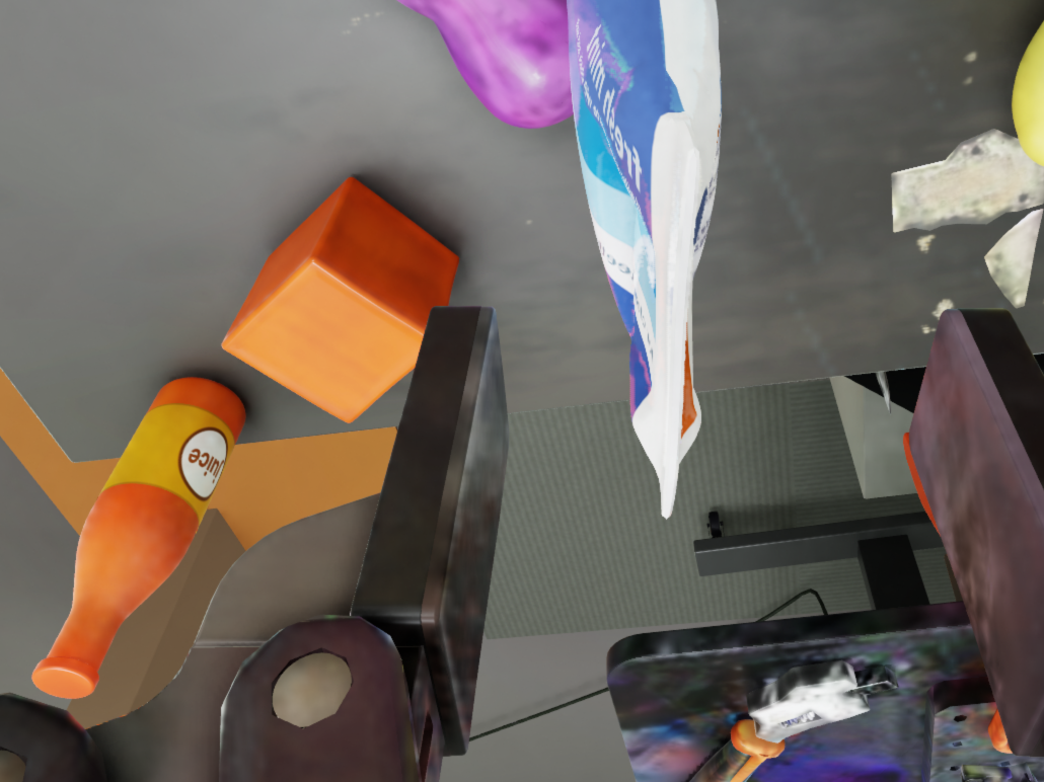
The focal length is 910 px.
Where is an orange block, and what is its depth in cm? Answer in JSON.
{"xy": [355, 321], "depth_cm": 26.2}
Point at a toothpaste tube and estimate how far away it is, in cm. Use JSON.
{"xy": [631, 24], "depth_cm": 12.3}
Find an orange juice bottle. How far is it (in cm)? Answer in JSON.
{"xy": [108, 559], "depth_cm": 27.5}
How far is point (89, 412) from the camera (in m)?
0.346
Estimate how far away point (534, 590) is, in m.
1.676
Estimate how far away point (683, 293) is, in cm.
9.3
